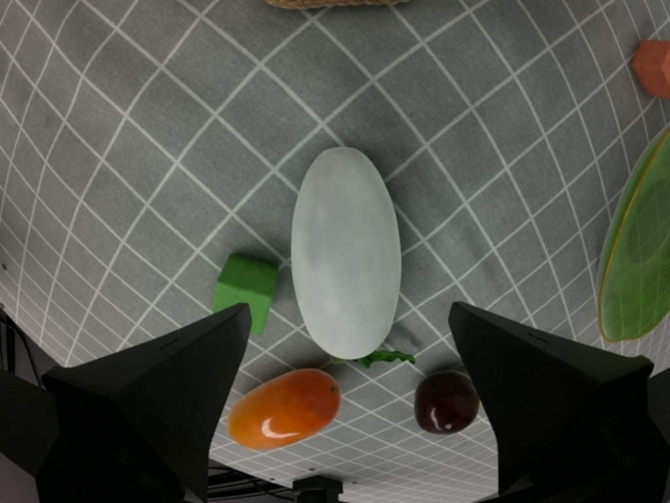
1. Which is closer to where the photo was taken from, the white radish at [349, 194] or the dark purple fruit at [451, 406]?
The white radish.
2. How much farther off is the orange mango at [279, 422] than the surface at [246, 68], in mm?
~61 millimetres.
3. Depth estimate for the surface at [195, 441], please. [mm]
~68 millimetres.
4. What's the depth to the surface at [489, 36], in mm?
~130 millimetres.
